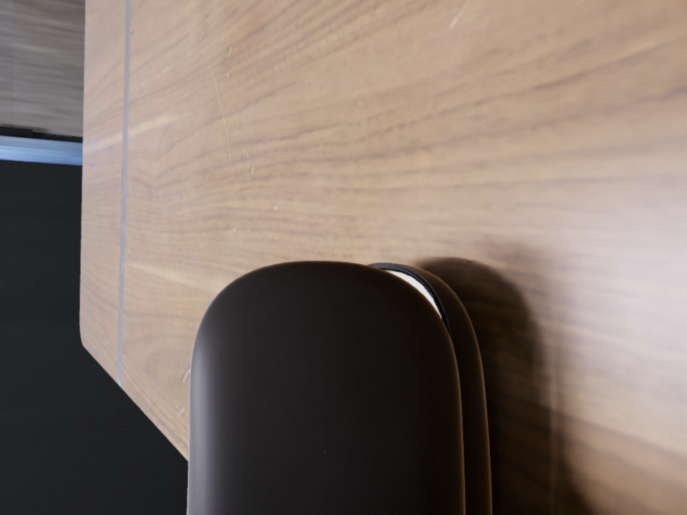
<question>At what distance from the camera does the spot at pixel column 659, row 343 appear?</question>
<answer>5.3 inches</answer>
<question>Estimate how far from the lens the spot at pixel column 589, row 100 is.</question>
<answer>5.9 inches</answer>
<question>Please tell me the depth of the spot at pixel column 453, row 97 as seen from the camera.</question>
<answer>7.5 inches</answer>
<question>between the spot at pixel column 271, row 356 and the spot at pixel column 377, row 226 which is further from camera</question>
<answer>the spot at pixel column 377, row 226</answer>
